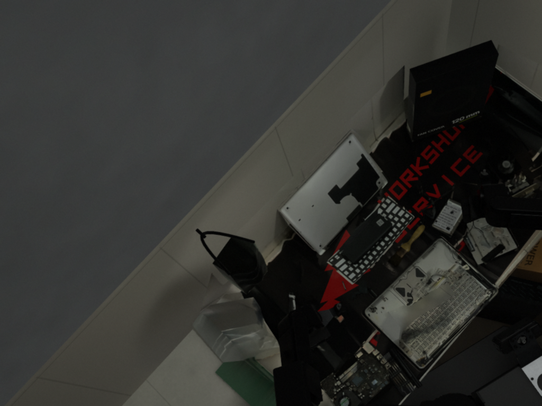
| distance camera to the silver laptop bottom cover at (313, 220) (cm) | 209 |
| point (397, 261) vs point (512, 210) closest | point (512, 210) |
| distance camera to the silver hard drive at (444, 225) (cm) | 209 |
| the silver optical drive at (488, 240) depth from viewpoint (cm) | 205 |
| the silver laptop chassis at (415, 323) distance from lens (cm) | 200 |
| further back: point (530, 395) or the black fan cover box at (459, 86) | black fan cover box at (459, 86) |
